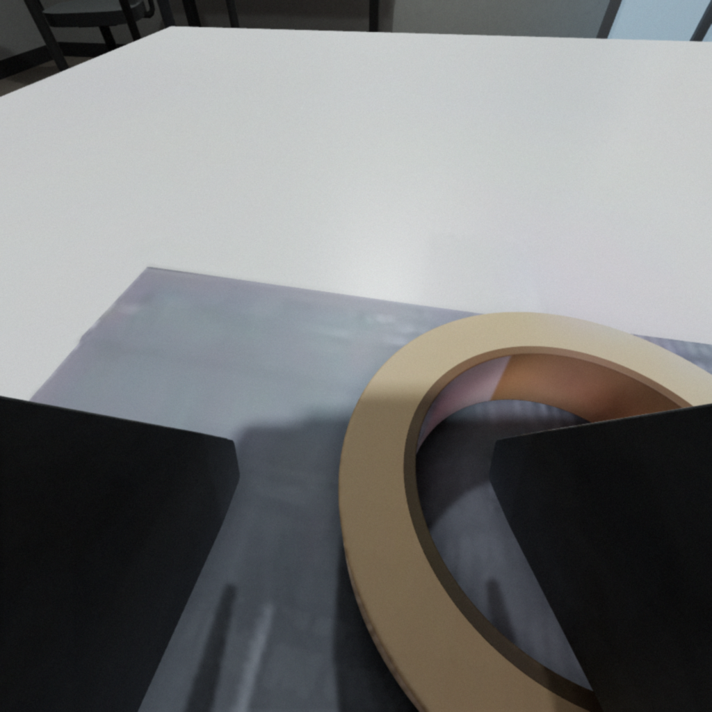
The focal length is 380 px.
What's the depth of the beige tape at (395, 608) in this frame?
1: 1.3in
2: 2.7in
2
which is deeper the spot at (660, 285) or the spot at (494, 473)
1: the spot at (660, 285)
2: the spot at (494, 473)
1
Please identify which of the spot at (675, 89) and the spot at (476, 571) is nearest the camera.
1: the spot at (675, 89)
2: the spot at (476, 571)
2
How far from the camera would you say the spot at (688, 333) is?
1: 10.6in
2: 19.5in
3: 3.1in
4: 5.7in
4
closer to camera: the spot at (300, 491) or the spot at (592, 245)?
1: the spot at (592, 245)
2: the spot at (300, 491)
2
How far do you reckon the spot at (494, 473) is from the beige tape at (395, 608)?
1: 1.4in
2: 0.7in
1
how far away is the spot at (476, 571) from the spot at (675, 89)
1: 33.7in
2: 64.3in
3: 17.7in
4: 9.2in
3
